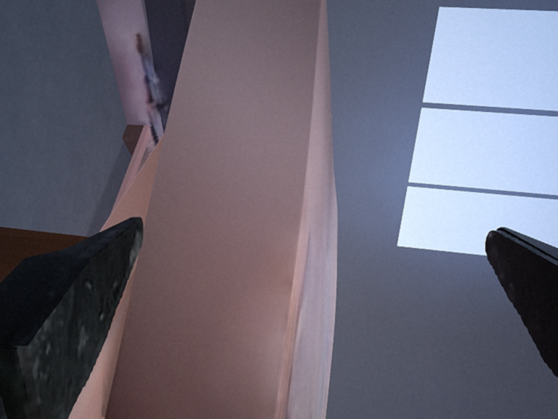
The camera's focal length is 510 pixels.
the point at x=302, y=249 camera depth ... 6 inches
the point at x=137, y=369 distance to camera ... 6 inches
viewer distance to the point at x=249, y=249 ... 6 inches
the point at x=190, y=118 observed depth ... 7 inches
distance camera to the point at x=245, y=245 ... 6 inches
